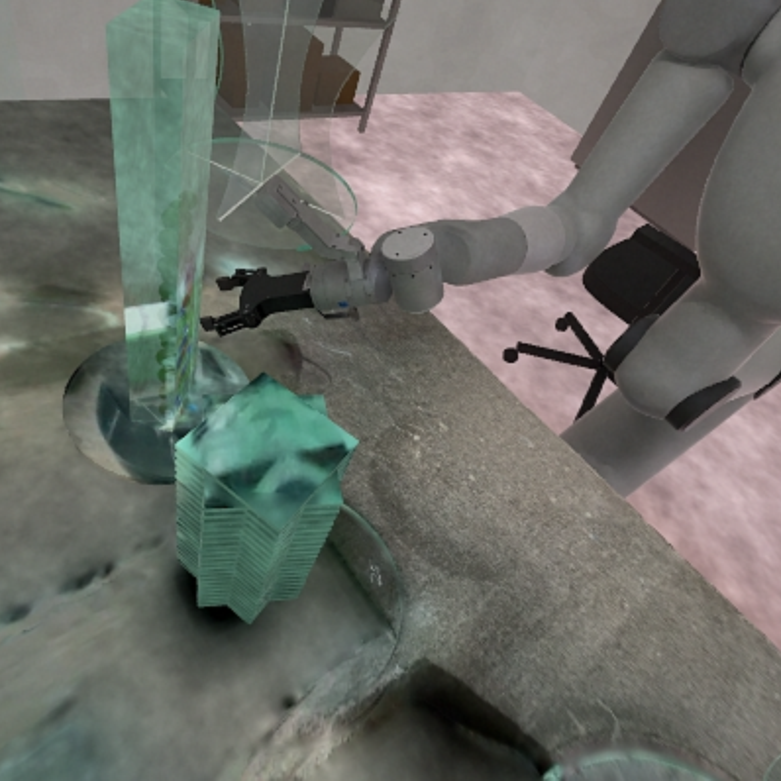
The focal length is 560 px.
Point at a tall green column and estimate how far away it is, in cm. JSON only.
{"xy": [122, 383], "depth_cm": 63.2}
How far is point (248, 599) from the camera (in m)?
0.467
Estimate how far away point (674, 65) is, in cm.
66.4
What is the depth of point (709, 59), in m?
0.641
